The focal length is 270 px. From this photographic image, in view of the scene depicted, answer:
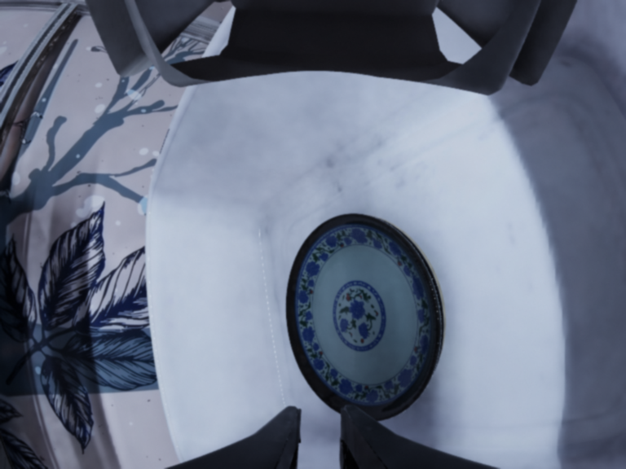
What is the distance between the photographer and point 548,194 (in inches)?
4.33

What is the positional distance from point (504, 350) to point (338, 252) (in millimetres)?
140

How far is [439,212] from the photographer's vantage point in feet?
0.541

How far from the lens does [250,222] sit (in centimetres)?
32.2

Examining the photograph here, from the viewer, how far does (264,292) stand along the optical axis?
1.021 ft

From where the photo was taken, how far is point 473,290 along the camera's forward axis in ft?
0.472

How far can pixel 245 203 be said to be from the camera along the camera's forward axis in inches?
11.84

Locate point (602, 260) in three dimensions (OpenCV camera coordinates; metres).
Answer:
(0.151, 0.014, 0.083)

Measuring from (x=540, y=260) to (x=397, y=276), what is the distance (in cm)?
9.0

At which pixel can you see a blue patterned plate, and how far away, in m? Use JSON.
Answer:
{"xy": [364, 295], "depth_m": 0.189}

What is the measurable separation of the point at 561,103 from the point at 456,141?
7.7 centimetres

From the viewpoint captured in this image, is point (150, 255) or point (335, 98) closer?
point (335, 98)

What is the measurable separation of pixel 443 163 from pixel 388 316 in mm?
109

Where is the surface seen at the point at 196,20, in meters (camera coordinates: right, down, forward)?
(-0.245, -0.448, 0.409)

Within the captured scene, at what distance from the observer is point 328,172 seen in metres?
0.246

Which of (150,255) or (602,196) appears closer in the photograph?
(602,196)

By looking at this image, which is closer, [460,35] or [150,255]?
[460,35]

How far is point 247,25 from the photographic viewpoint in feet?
0.050
